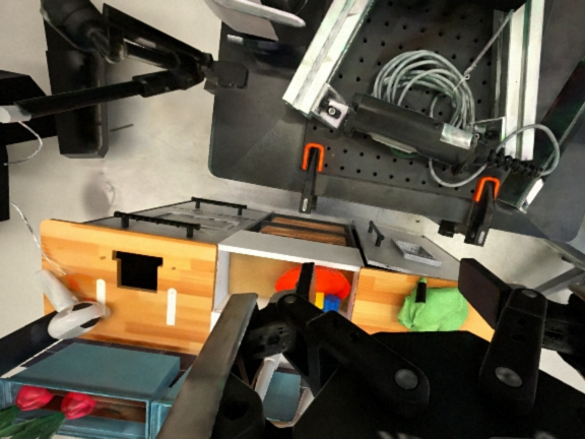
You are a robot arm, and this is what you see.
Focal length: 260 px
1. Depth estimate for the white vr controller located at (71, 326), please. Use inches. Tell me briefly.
Estimated at 23.8 inches.
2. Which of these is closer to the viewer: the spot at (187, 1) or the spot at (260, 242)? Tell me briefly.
It looks like the spot at (260, 242) is nearer.
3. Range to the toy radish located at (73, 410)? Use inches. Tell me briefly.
Depth: 20.5 inches.
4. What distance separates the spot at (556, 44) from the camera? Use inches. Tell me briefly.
About 12.2 inches.
